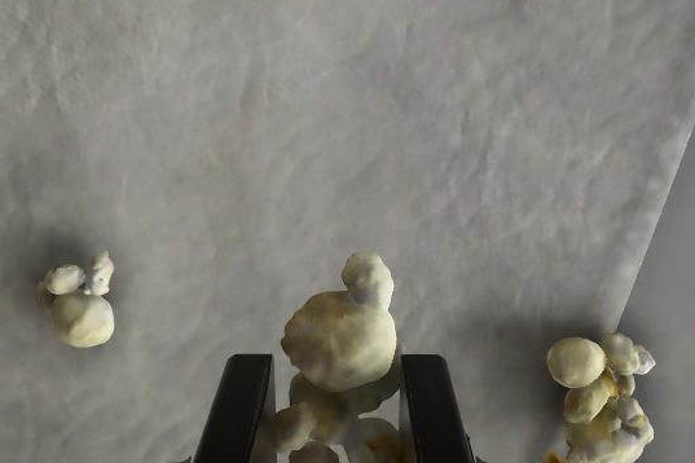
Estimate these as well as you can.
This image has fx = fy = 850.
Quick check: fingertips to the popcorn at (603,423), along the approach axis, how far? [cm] 6.2 cm
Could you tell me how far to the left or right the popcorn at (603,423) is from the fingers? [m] 0.061 m right
